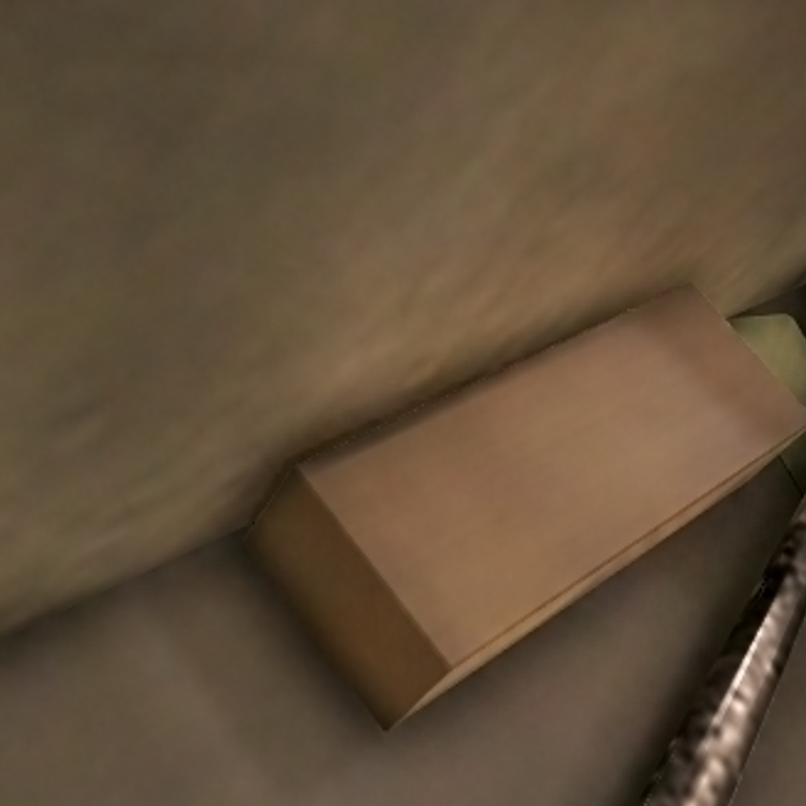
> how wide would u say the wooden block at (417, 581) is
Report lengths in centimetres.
~2.7cm.
